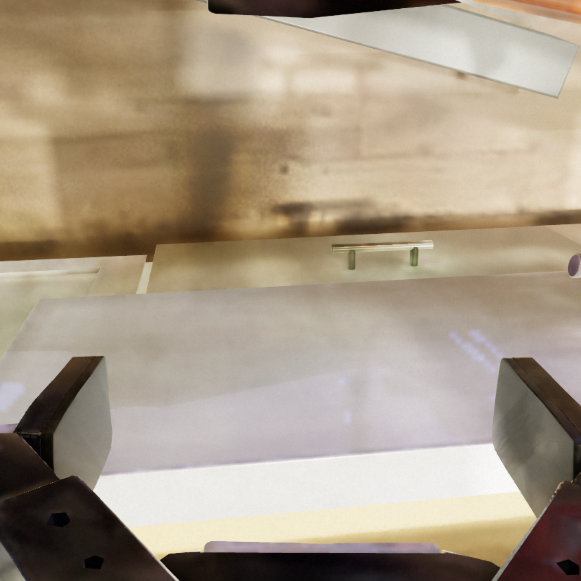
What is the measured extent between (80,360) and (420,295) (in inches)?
8.45

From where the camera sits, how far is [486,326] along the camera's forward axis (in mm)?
278

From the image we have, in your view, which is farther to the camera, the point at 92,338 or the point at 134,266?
the point at 134,266

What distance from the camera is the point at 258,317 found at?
0.290m

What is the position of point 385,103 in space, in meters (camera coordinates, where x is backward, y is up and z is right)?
(-1.015, 0.299, 0.153)

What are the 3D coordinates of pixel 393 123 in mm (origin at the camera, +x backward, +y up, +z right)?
(-1028, 271, 167)

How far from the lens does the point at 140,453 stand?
0.189 metres

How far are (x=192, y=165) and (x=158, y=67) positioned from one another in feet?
0.505

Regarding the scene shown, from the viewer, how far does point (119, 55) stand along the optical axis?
3.073 ft

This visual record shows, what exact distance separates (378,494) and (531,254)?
0.741 m

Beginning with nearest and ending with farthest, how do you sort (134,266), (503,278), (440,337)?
1. (440,337)
2. (503,278)
3. (134,266)

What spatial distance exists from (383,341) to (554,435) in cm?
15.2

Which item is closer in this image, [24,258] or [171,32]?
[171,32]

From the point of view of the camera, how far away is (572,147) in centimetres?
108.4

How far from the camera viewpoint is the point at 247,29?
0.949m

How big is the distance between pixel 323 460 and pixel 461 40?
86.3 cm

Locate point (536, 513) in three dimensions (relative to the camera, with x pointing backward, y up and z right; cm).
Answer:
(-11.7, -4.1, 4.6)

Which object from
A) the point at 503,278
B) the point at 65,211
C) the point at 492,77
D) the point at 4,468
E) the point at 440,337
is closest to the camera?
the point at 4,468

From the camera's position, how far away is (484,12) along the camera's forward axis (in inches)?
38.94

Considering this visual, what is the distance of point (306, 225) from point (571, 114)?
1.563 feet

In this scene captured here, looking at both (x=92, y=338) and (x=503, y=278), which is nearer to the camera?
(x=92, y=338)

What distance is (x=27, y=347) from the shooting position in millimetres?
261

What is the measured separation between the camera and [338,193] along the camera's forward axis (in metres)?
1.055
